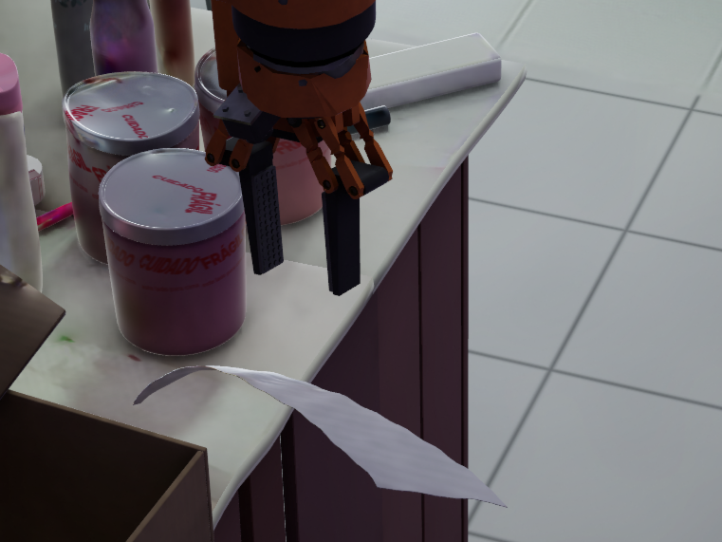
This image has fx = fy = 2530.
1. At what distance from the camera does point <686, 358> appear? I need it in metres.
~3.36 m
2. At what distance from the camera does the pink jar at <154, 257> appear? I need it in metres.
~1.69 m
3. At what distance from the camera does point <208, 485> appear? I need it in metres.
~1.47 m
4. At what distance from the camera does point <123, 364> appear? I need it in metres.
~1.74 m
